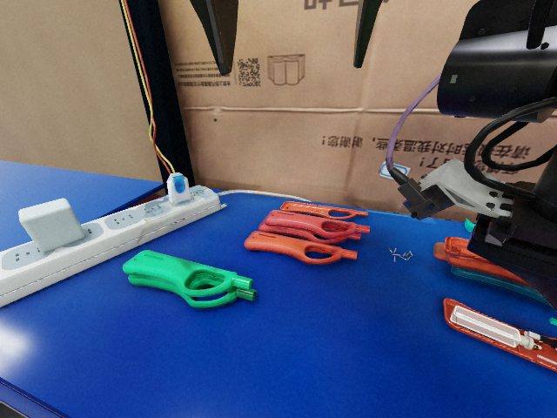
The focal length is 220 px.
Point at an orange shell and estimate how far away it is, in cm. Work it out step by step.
Position in the image: (260, 239)
Edges: (246, 239), (340, 257)
Size in the image = sqrt((340 - 246)^2 + (257 - 239)^2) = 96 px
Actual size ≈ 13.0 cm
Depth = focal length * actual size / size in the image = 220 * 13.0 / 96 = 29.8 cm
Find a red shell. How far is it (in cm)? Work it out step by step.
Position in the image: (298, 218)
Edges: (266, 216), (354, 231)
Size in the image = sqrt((354 - 266)^2 + (231 - 216)^2) = 89 px
Actual size ≈ 13.1 cm
Depth = focal length * actual size / size in the image = 220 * 13.1 / 89 = 32.4 cm
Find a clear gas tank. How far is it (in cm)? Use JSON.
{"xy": [469, 322], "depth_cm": 21.0}
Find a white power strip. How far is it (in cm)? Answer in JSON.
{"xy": [54, 229], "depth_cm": 27.0}
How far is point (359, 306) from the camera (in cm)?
23.9
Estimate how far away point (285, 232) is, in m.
0.34
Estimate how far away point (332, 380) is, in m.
0.18
